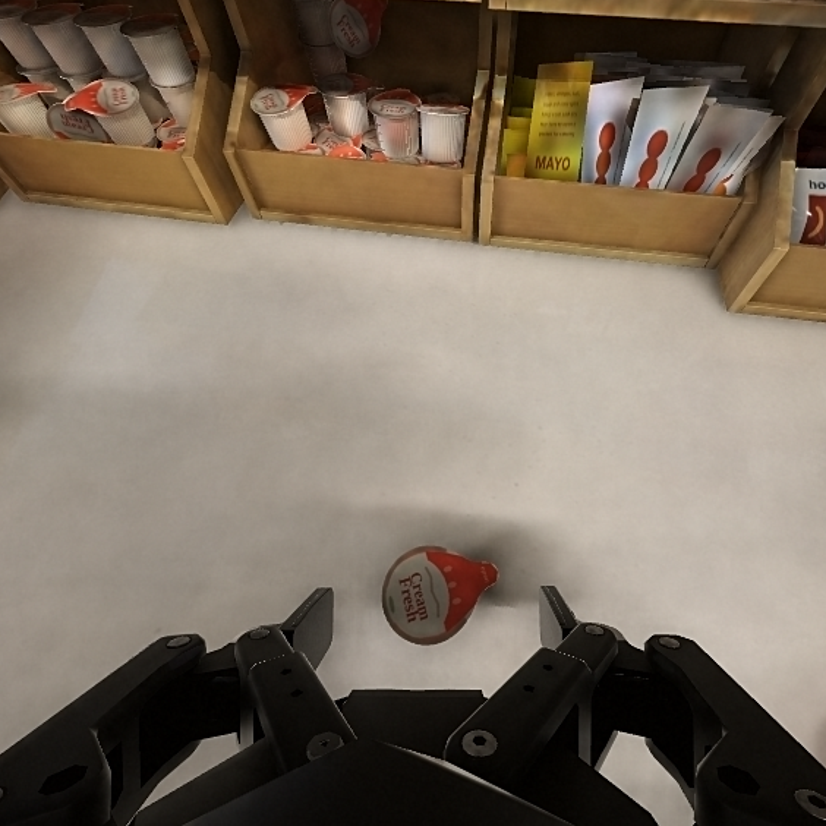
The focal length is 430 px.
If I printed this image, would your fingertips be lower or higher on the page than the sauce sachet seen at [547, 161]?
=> lower
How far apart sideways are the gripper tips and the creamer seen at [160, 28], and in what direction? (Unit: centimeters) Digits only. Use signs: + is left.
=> +17.9
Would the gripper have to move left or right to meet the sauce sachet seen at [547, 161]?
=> right
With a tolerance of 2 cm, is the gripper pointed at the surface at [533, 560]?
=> nope
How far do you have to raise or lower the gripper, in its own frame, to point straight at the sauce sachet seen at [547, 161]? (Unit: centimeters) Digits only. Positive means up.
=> +23.3
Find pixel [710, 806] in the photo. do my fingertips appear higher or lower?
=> higher
